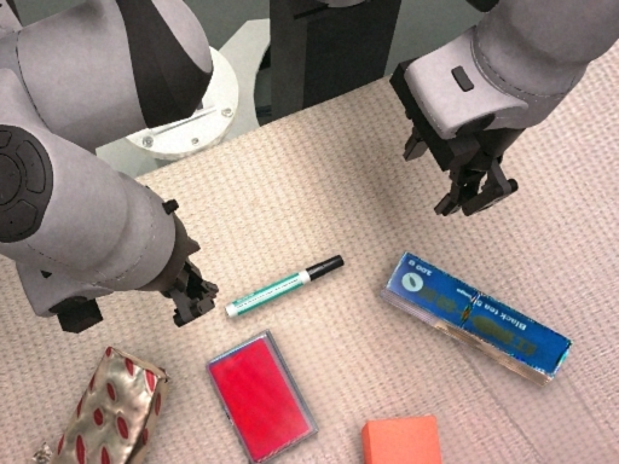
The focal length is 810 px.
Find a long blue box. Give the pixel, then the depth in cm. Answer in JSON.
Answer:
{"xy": [420, 297], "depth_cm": 89.0}

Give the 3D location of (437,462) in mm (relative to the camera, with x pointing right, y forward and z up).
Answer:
(129, 816, -232)

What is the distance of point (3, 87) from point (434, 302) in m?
0.524

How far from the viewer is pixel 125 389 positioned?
85.3cm

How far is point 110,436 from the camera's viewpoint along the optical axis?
83.8cm

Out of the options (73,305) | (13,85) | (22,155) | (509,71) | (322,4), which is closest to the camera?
(22,155)

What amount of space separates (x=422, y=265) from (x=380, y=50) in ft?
1.433

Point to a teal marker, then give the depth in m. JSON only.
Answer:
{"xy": [258, 297], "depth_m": 0.917}

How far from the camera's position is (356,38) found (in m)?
1.148

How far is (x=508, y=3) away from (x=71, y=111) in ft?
1.008

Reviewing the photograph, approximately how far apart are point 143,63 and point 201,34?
0.057 metres

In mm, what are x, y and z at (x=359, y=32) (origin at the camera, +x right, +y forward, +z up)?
(71, 1137, 281)

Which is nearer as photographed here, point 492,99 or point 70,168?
point 70,168

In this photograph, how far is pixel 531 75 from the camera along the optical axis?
0.583 meters

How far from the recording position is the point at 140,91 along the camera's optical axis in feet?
1.753

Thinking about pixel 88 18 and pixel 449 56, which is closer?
pixel 88 18

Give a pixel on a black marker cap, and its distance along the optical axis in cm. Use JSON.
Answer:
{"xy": [335, 262], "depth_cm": 93.6}

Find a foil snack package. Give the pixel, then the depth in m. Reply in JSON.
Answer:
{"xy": [117, 382], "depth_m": 0.855}

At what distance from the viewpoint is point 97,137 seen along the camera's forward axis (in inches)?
22.18

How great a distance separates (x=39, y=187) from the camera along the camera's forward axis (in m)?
0.483

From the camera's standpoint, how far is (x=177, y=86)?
0.539m

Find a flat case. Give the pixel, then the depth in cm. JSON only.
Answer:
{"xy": [260, 429], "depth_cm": 87.1}
